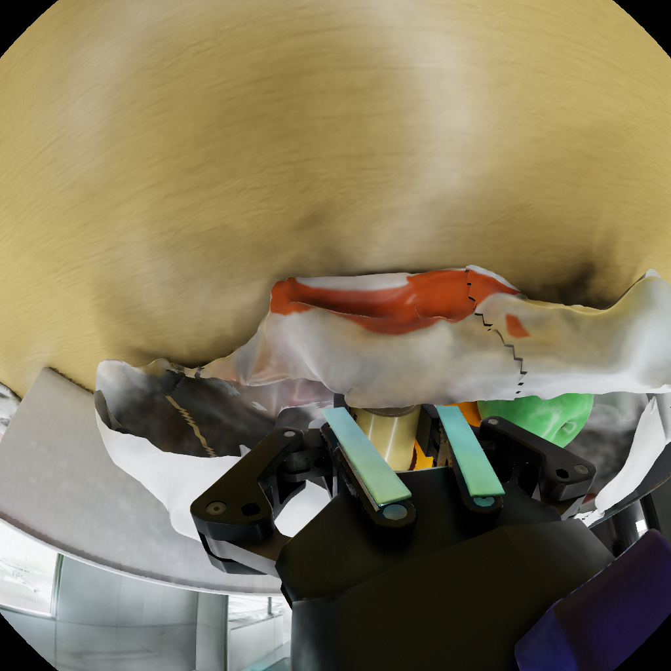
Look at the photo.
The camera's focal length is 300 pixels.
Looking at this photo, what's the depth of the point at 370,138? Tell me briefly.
Looks like 101 mm.
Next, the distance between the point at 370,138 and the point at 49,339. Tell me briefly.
That's roughly 283 mm.
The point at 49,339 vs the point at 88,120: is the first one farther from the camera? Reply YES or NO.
YES.
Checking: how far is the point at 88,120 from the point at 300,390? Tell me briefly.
Around 196 mm.
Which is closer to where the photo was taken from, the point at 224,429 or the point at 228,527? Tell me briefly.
The point at 228,527 sits closer.
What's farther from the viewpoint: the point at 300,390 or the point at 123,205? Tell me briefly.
Farther: the point at 300,390
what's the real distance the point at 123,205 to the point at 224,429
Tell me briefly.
Looks like 169 mm.
